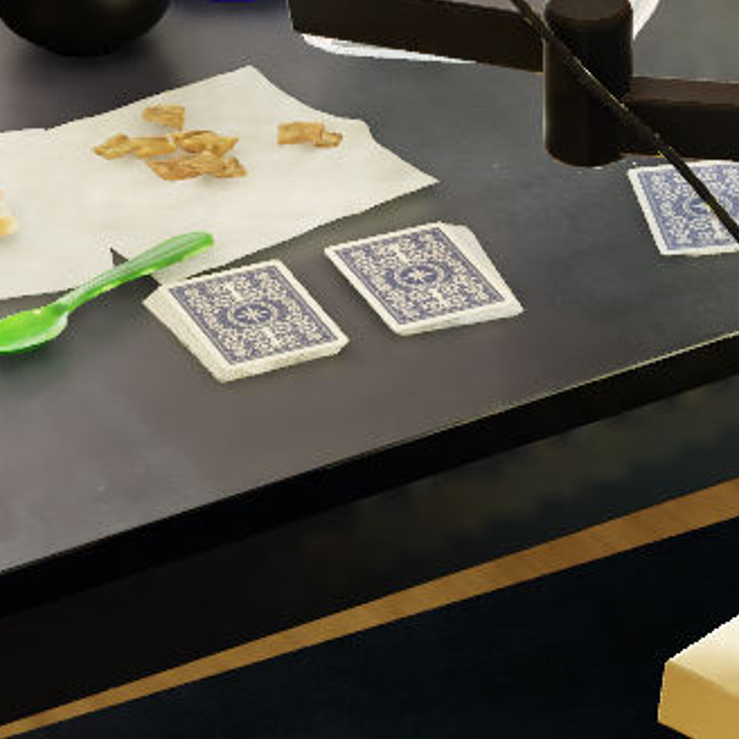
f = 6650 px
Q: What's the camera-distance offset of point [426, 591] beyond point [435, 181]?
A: ~1.08 m
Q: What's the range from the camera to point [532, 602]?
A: ~3.50 m
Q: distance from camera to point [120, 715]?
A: ~3.42 m
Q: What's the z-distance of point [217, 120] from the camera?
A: ~3.33 m
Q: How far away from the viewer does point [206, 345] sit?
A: ~3.13 m
